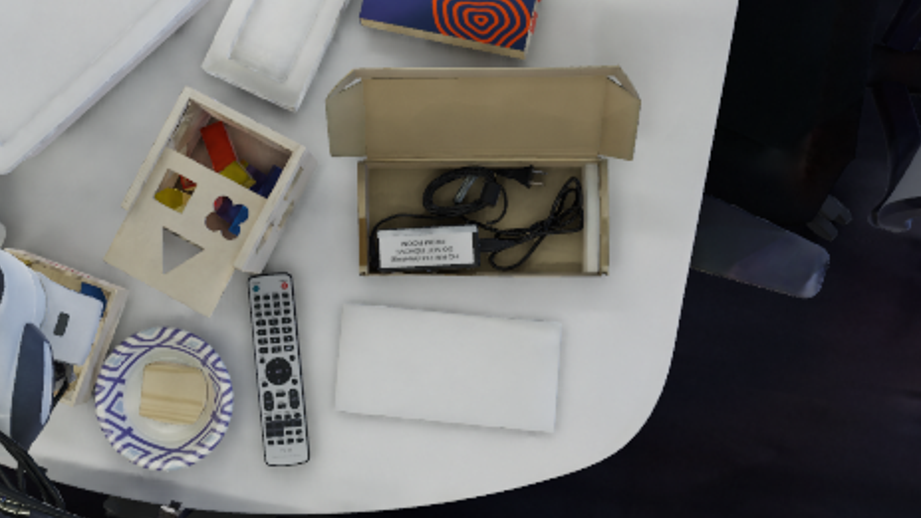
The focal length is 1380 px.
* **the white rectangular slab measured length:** 0.23m
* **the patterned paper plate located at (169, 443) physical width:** 0.15m
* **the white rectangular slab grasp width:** 0.12m
